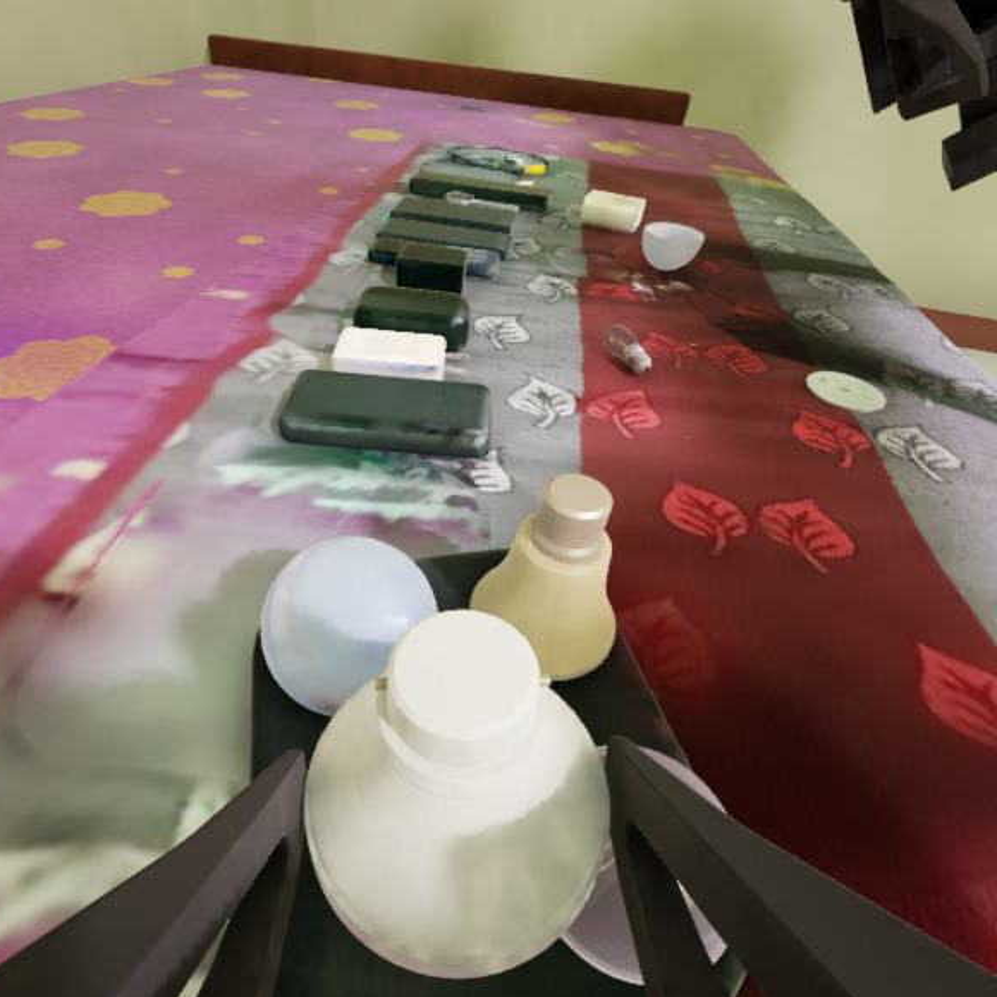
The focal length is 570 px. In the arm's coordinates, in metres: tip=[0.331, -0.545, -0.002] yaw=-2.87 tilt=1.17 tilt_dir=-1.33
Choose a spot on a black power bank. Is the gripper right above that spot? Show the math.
Black power bank: at (456, 425)
Spot straight below the gripper: (437, 861)
Error right in the image ≈ 0.010 m
Error up in the image ≈ 0.238 m
Image right, in the arm's axes = (cos(yaw), sin(yaw)) = (cos(-2.87), sin(-2.87)) = (-0.963, -0.268)
Image up, in the arm's axes = (-sin(yaw), cos(yaw)) = (0.268, -0.963)
Move = error right × image right + error up × image up = 0.010 × (-0.963, -0.268) + 0.238 × (0.268, -0.963) = (0.054, -0.232) m
Target = tip + move = (0.331, -0.545) + (0.054, -0.232) = (0.385, -0.777) m
Length of the move = √(0.054² + (-0.232)²) = 0.238 m
Lined up (within 0.02 m)? 0.238 ≥ 0.02, so no
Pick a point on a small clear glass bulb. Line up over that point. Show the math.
Small clear glass bulb: at (631, 358)
Spot straight below the gripper: (437, 861)
Error right in the image ≈ 0.145 m
Error up in the image ≈ 0.354 m
Image right, in the arm's axes = (cos(yaw), sin(yaw)) = (cos(-2.87), sin(-2.87)) = (-0.963, -0.268)
Image up, in the arm's axes = (-sin(yaw), cos(yaw)) = (0.268, -0.963)
Move = error right × image right + error up × image up = 0.145 × (-0.963, -0.268) + 0.354 × (0.268, -0.963) = (-0.045, -0.380) m
Target = tip + move = (0.331, -0.545) + (-0.045, -0.380) = (0.286, -0.925) m
Length of the move = √((-0.045)² + (-0.380)²) = 0.383 m
Already lined up (within 0.02 m)? 0.383 ≥ 0.02, so no
